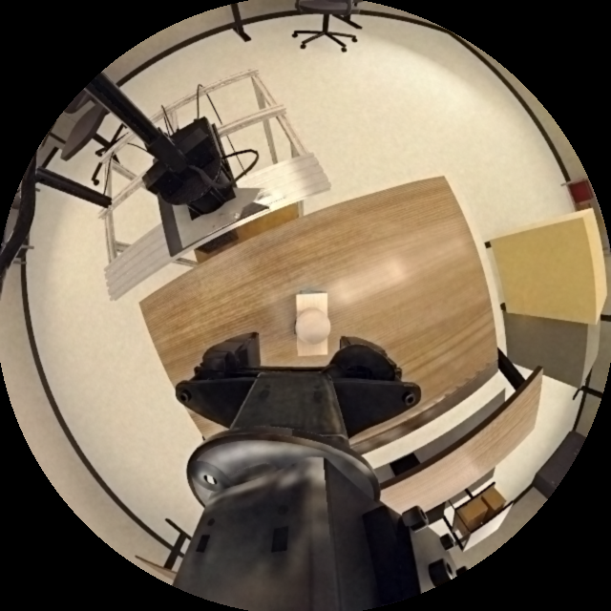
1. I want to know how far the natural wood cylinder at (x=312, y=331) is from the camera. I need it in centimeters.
Its depth is about 17.2 cm.
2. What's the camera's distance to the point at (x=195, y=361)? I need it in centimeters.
32.7 cm or so.
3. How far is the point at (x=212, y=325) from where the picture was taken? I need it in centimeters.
32.3 cm, roughly.
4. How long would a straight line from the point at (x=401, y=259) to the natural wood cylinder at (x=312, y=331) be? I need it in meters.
Around 0.229 m, point to point.
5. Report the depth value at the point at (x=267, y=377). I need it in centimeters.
7.3 cm, roughly.
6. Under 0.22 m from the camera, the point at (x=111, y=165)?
nope
